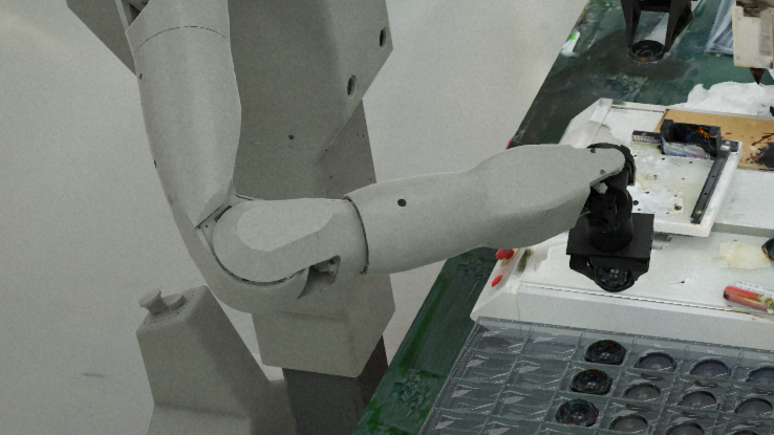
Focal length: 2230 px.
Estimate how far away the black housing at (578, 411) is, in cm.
289.9
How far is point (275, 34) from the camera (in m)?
2.87
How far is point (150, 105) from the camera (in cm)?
255.4
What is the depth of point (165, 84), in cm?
254.8
